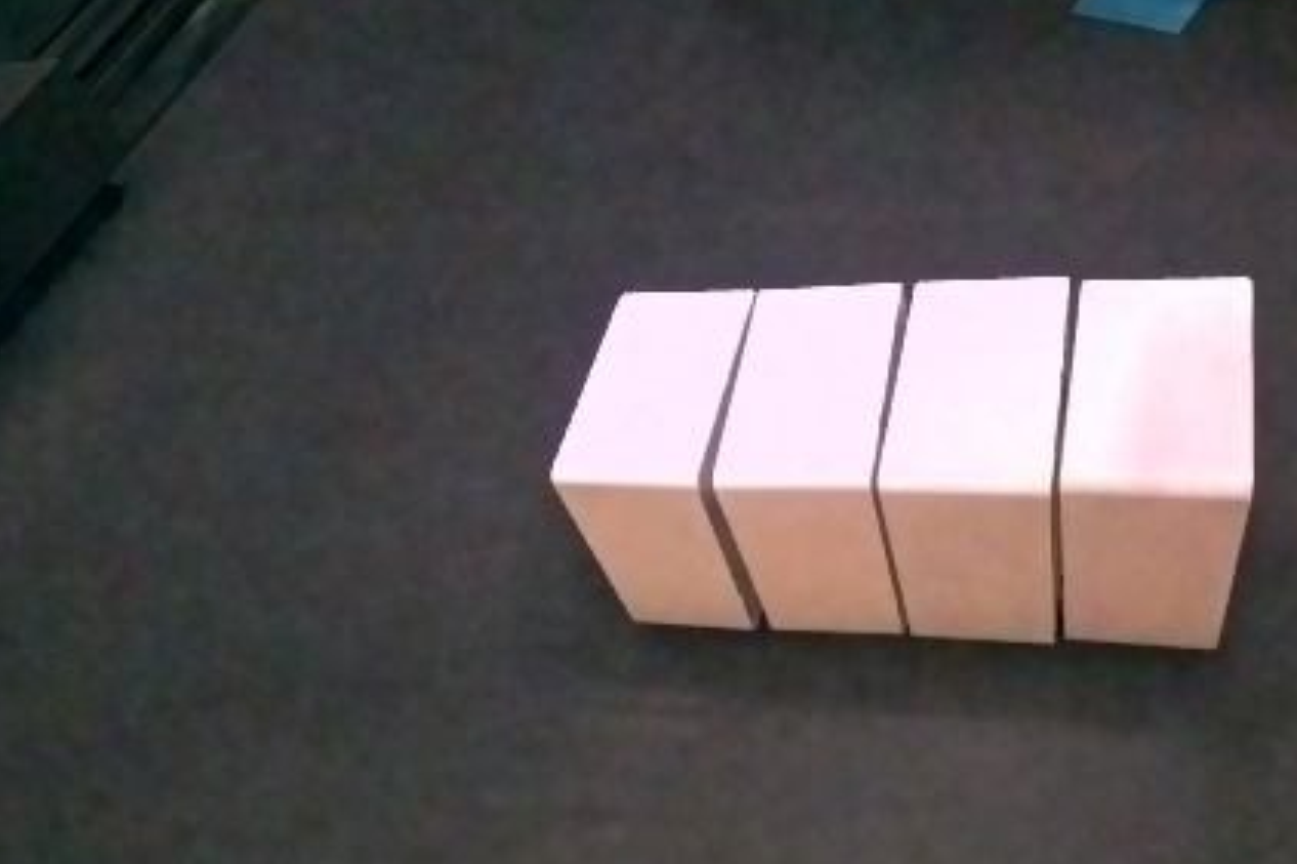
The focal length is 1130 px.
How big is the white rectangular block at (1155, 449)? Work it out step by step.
Physical size ≈ 4.9 cm
Edge pixels: (1155, 279), (1155, 645)
Size in pixels = 645 − 279 = 366 px
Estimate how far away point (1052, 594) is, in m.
0.152
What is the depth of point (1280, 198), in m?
0.204
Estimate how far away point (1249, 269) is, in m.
0.197
